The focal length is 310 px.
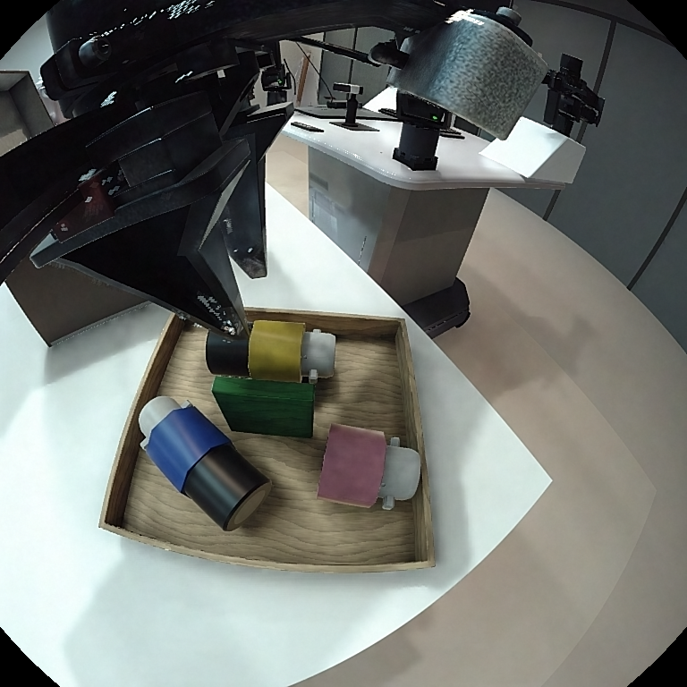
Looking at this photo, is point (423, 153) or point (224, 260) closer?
point (224, 260)

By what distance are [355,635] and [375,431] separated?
0.091 m

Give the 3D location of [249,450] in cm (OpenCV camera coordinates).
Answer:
(-4.3, 4.9, 13.1)

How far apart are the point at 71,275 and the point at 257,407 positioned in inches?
5.96

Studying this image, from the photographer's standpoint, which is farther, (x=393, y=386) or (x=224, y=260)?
(x=393, y=386)

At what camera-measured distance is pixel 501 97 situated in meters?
0.040

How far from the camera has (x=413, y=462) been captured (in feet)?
0.358

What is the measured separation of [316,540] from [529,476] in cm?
11.6

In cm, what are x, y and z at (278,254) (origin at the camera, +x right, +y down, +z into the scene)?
(-5.2, -7.1, 23.4)

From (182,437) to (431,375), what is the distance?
0.135 m

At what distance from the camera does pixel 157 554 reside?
0.094 meters

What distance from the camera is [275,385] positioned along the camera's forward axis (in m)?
0.112

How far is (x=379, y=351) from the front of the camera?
177mm

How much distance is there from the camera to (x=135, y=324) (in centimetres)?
17.4

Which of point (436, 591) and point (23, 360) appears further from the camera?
point (23, 360)

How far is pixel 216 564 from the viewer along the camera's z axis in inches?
3.85

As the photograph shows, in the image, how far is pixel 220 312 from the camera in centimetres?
10.7
